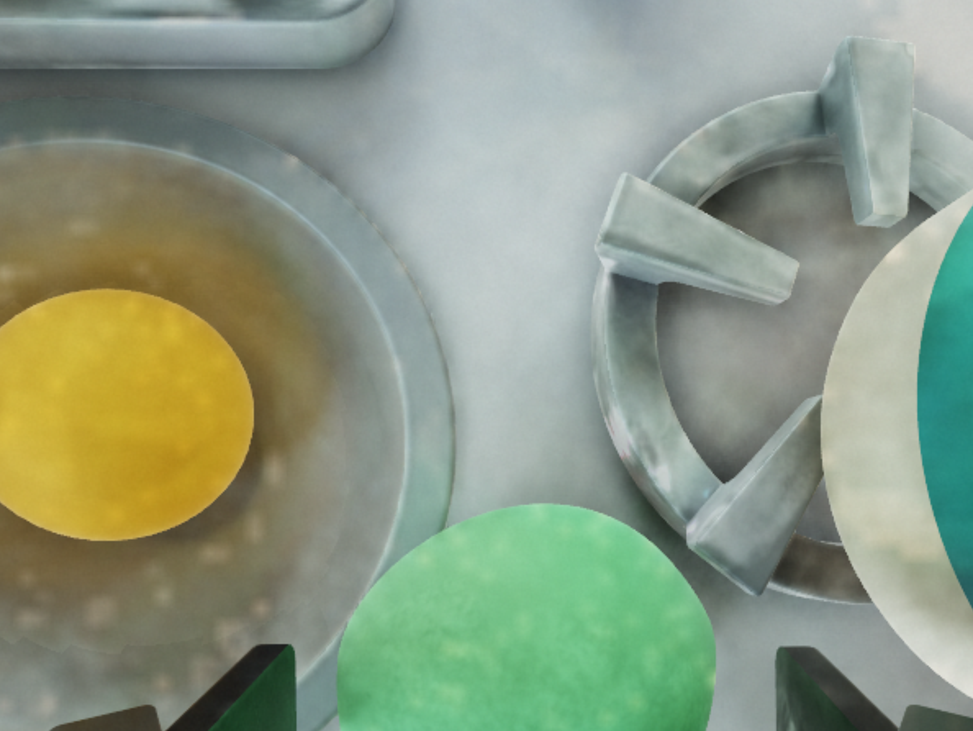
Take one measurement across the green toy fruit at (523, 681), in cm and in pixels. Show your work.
Physical size: about 6.4 cm
Edge pixels: (335, 681), (715, 681)
Size in pixels = 715 - 335 = 380 px
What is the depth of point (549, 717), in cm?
10.5
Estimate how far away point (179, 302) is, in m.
0.21
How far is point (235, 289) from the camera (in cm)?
21.0
